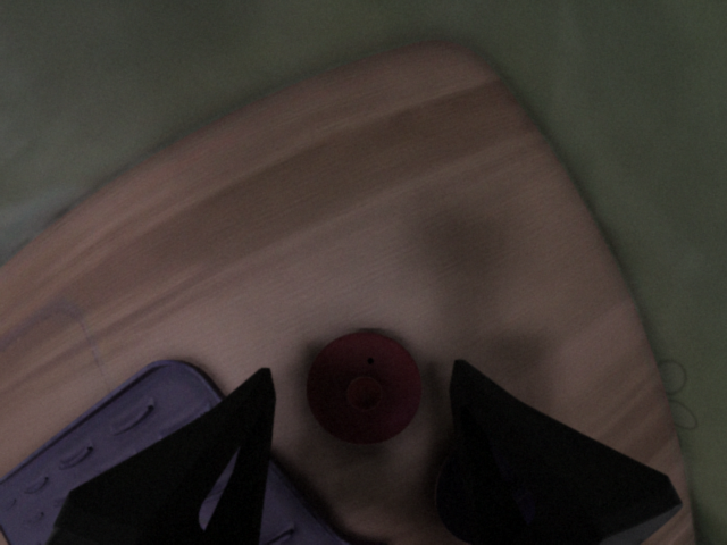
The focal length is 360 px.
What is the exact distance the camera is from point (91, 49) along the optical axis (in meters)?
0.095

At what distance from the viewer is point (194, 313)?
0.150 metres

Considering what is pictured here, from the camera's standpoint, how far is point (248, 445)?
0.313ft

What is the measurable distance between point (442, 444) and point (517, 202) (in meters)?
0.117

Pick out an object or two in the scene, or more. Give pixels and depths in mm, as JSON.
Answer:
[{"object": "red teapot lid", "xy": [361, 368], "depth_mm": 133}]

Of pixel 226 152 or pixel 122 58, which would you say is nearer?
pixel 122 58

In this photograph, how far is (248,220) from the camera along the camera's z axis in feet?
0.520

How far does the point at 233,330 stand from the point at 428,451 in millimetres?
99

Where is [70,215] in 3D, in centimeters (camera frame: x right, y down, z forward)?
(-16.9, -3.3, 16.0)

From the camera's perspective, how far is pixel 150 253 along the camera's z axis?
0.155 metres

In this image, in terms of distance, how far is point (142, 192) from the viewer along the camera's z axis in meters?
0.162

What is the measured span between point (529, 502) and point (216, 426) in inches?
5.16

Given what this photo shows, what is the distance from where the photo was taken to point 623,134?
0.122 m

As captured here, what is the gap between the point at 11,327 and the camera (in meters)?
0.146

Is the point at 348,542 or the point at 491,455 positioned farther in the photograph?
the point at 348,542

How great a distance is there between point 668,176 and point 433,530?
0.602ft

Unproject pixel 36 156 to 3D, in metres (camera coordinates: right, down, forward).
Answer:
(-0.162, -0.058, 0.121)

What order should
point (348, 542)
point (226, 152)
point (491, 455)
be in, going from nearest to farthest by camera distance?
point (491, 455) < point (348, 542) < point (226, 152)
